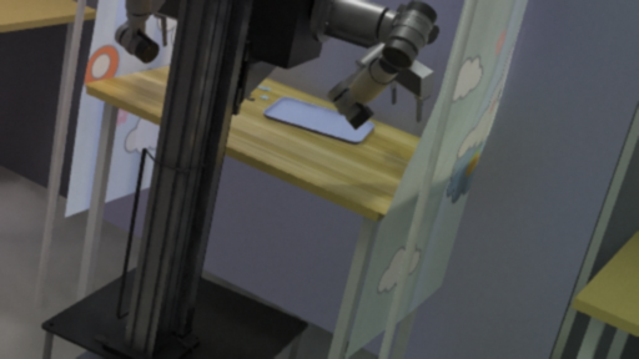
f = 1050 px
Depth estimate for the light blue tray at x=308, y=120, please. 3.02m
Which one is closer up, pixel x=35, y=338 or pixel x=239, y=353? Pixel x=239, y=353
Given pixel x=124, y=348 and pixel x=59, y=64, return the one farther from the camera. Pixel x=59, y=64
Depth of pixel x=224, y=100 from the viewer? 2.29m
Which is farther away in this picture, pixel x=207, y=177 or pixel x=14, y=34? Pixel x=14, y=34
